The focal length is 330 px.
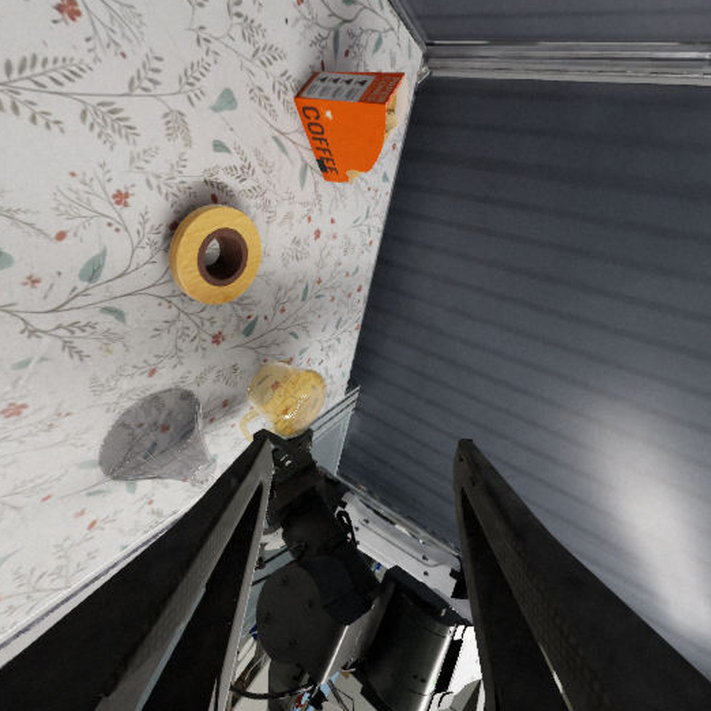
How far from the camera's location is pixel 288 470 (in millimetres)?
373

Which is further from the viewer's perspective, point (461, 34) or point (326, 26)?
point (461, 34)

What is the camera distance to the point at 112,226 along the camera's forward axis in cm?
26.2

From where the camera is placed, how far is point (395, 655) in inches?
11.57

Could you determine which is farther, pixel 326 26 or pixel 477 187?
pixel 477 187

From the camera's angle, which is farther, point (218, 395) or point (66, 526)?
point (218, 395)

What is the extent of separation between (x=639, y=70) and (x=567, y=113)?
0.097 m

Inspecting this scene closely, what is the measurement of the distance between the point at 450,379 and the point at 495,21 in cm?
63.9

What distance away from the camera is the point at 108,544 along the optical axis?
0.403m

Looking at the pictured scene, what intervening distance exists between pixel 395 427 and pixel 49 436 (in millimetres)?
682

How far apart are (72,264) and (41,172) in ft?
0.214

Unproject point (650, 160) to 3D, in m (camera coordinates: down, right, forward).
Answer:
(-0.313, 0.467, 0.473)

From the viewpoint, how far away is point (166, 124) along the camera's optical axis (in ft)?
0.849

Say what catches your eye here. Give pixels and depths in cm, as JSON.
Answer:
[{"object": "orange coffee filter holder", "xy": [335, 115], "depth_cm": 33.6}, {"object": "yellow glass coffee pot", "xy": [278, 380], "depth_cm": 47.1}, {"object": "wooden ring", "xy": [232, 269], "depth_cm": 35.2}, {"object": "grey dripper", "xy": [157, 440], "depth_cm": 34.8}]

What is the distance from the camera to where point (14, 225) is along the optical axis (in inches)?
8.54

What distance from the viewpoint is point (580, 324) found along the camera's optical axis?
58.6 centimetres

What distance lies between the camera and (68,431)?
0.309 metres

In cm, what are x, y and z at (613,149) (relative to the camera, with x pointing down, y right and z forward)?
(-34.2, 42.4, 49.0)
